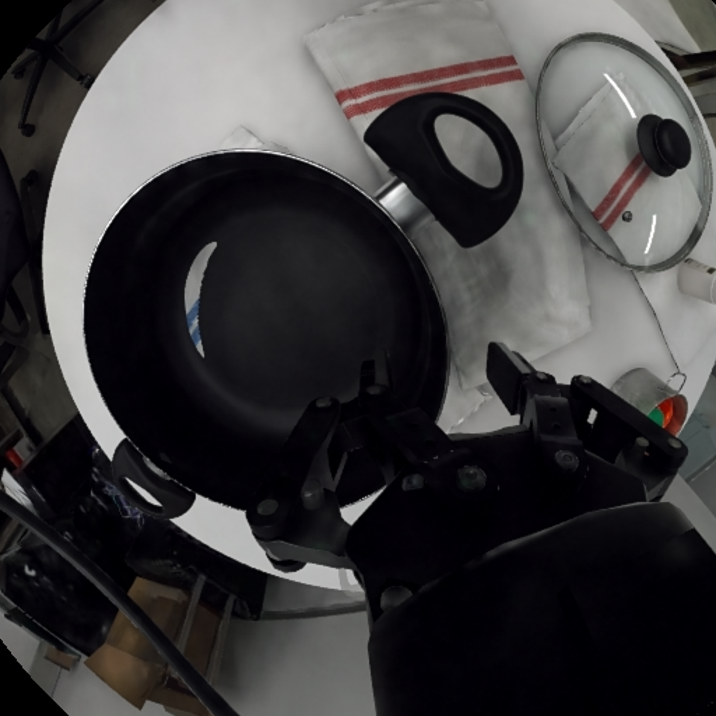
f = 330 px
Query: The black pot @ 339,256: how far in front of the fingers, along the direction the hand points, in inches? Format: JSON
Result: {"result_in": 4.1}
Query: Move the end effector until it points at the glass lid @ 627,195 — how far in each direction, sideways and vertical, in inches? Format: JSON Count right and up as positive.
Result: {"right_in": 7.0, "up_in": 4.3}
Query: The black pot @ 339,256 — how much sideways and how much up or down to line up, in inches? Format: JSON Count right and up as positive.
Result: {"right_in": -2.2, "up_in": 1.6}
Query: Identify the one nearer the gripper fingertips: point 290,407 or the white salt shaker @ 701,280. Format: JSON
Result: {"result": "point 290,407"}
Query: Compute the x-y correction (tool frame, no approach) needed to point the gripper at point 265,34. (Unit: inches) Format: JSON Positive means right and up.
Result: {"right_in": -4.7, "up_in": 9.6}
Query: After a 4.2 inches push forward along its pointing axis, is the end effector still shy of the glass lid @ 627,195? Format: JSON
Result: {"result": false}
